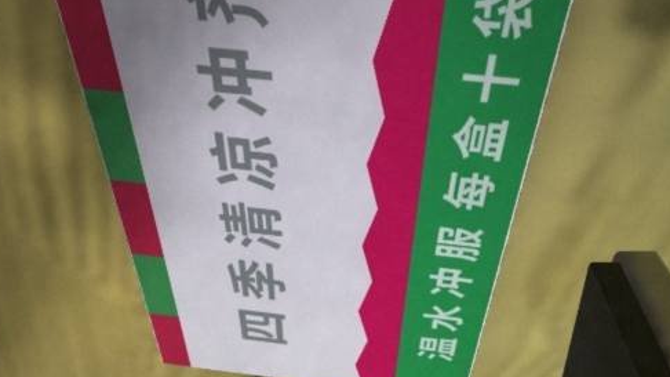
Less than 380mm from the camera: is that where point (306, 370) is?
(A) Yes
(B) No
A

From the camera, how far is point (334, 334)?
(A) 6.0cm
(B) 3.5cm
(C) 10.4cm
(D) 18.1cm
D

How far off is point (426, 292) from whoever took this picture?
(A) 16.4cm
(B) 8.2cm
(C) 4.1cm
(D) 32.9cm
A

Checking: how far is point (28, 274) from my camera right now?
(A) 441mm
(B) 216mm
B

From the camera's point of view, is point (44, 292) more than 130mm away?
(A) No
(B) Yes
B

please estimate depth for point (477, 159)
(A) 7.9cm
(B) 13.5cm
B

